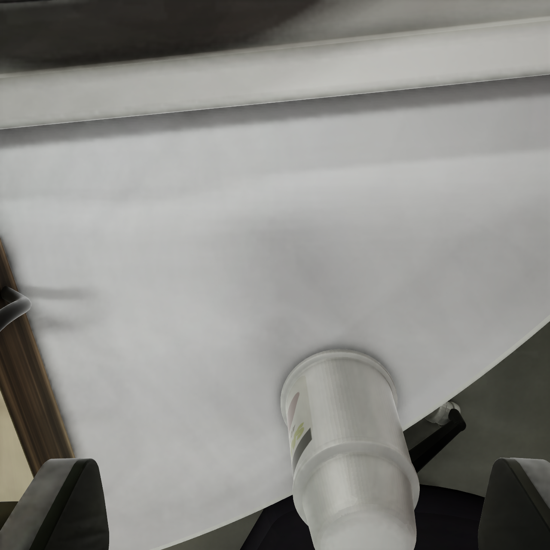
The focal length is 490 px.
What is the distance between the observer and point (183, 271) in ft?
0.60

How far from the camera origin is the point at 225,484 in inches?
8.37

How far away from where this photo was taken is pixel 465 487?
1.10 meters

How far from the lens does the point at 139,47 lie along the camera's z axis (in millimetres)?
153

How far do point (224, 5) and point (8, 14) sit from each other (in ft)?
0.22

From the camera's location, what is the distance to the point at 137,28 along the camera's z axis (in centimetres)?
15.1

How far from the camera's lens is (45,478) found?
6.8 cm

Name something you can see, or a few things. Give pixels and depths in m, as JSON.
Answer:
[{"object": "white shaker", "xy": [337, 410], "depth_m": 0.159}]

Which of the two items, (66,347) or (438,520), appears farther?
(438,520)

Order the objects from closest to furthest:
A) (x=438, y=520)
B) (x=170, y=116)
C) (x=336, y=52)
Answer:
1. (x=336, y=52)
2. (x=170, y=116)
3. (x=438, y=520)

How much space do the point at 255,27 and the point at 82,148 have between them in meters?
0.07

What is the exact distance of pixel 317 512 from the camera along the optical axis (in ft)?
0.44

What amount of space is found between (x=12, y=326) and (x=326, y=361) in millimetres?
116

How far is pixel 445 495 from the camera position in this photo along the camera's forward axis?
0.60m

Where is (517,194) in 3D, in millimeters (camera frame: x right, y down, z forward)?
(85, -28, 171)

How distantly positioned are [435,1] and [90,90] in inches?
4.13

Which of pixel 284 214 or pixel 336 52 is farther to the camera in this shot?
pixel 284 214

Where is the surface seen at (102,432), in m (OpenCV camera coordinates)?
(-0.072, 0.066, 0.205)
